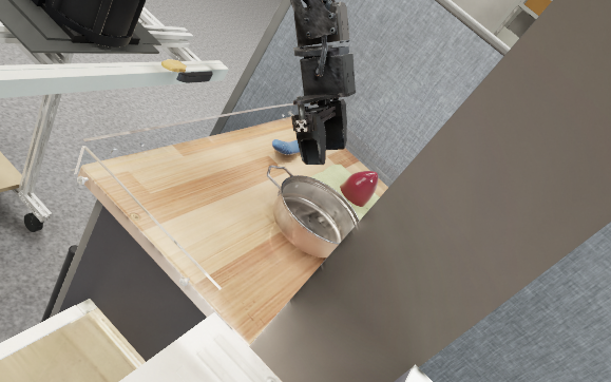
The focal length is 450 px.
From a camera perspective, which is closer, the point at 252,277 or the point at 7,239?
the point at 252,277

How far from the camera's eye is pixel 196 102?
1773 mm

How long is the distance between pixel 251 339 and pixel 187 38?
1.586ft

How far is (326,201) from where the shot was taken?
20.22 inches

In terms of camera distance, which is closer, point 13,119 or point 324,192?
point 324,192

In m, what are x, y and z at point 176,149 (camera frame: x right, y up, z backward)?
(-0.129, 0.041, -0.460)

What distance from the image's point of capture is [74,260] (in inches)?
16.84

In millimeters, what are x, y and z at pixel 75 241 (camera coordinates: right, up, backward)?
(-523, -115, -1036)

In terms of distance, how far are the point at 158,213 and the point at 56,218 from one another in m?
0.809

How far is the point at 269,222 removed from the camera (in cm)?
45.5

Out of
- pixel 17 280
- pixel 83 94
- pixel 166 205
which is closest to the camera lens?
pixel 166 205

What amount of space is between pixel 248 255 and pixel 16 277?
28.88 inches

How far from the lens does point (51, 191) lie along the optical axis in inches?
43.38

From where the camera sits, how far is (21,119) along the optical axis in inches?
48.09

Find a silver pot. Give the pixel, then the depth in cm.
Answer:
(318, 209), 51.7 cm

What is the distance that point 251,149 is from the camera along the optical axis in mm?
538

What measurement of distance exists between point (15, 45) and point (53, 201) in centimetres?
65.1

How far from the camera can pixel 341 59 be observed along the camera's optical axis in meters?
0.431
